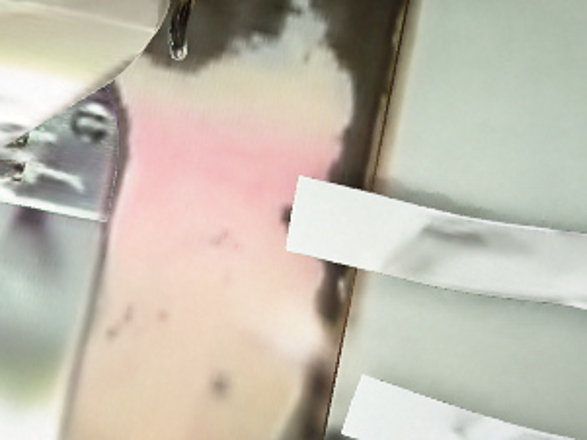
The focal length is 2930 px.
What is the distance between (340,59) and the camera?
2.106 ft

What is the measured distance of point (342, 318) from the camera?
0.627 meters

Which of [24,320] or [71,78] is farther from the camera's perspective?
[24,320]

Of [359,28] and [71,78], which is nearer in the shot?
[71,78]

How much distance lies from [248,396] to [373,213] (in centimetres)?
4.7

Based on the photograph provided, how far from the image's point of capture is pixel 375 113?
2.099ft

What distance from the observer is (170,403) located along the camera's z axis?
0.618m

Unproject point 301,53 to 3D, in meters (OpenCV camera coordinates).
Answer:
(0.002, -0.037, 0.641)

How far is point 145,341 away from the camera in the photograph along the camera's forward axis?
62.1 cm

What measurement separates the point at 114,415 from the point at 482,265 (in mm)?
85

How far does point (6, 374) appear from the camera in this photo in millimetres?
615

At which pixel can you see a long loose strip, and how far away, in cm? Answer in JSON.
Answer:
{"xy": [478, 250], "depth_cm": 62.7}

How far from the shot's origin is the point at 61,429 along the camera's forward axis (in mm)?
614

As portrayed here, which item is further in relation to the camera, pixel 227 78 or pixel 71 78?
pixel 227 78

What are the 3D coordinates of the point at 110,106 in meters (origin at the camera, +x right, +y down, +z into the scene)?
(-0.040, -0.025, 0.633)

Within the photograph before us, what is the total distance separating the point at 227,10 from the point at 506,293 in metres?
0.087

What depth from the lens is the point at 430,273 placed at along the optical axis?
0.625 metres
